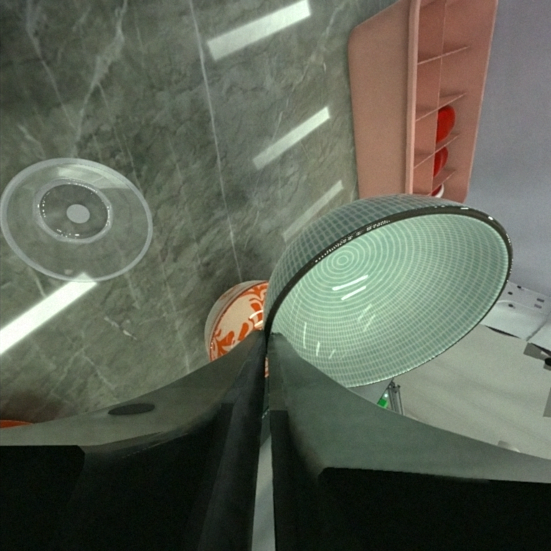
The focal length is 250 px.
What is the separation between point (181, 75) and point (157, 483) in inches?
10.18

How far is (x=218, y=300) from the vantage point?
0.798 ft

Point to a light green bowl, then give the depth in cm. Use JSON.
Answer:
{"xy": [446, 272], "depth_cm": 13.4}

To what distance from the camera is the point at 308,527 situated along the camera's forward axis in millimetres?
18

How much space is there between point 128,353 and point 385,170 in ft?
1.215

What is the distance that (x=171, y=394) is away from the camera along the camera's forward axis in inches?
1.63

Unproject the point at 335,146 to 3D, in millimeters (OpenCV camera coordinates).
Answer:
(80, -171, 338)

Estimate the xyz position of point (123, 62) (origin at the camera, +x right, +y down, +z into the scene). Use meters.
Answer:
(-0.105, -0.147, 0.175)

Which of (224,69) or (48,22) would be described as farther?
(224,69)

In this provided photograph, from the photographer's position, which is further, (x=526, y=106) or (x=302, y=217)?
(x=526, y=106)

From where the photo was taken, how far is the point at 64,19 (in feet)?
0.500

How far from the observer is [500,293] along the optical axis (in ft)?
0.372

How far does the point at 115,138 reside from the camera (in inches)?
7.24

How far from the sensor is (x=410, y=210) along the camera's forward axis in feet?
0.255

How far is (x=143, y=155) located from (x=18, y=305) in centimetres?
13.9

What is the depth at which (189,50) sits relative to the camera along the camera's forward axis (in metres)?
0.199

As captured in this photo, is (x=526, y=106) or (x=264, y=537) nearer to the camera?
(x=526, y=106)
